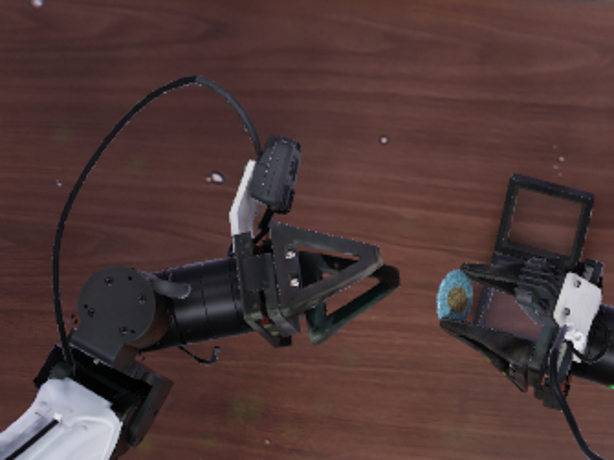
Would the surface at (290, 239) be more than 4.9 m from the camera in this shot? Answer: no
Let me check the distance from the surface at (389, 70) to the surface at (290, 239). [meters] Answer: Roughly 0.41 m in a straight line.
How much distance separates the camera from the surface at (319, 438) in meters? Answer: That's 3.06 m.
Compute the norm of the vector from the surface at (514, 90) to the surface at (319, 438). [meters] Answer: Close to 0.33 m.
